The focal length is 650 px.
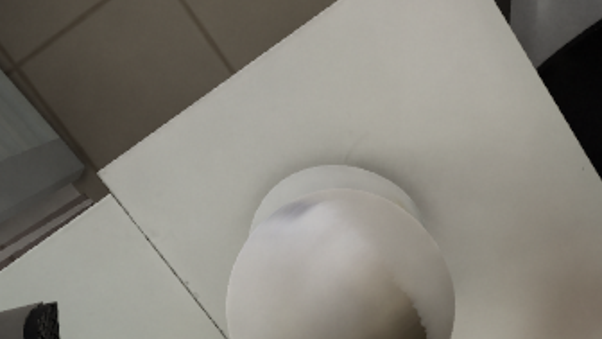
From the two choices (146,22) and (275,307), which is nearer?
(275,307)

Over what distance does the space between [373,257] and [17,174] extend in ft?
3.22

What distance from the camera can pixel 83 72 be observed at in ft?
4.09

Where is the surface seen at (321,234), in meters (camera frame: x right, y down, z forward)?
(0.006, 0.020, 0.201)

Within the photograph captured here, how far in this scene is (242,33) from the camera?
121.5 centimetres

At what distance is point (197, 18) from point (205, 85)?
0.12 metres

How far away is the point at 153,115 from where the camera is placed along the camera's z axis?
1257 mm

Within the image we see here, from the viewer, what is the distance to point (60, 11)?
1226 millimetres

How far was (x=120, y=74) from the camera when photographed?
1244mm

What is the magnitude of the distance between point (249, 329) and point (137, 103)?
3.624ft

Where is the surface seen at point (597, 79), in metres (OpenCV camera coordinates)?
(0.449, -0.136, 0.962)

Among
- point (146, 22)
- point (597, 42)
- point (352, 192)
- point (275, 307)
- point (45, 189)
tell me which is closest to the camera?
point (275, 307)

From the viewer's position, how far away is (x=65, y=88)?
49.42 inches

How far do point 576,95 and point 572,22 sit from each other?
16.0 centimetres

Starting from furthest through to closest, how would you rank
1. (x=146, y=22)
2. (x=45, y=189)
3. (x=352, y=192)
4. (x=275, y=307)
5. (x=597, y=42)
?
(x=146, y=22)
(x=45, y=189)
(x=597, y=42)
(x=352, y=192)
(x=275, y=307)

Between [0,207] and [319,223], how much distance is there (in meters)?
0.88

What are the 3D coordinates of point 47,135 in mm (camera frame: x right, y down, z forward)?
(-468, -63, 1232)

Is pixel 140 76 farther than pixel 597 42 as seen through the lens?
Yes

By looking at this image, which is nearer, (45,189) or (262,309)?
(262,309)

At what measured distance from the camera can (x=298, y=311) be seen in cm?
19.2

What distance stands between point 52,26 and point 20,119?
0.18 meters

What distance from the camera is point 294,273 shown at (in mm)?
196

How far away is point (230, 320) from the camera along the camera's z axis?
0.707 ft
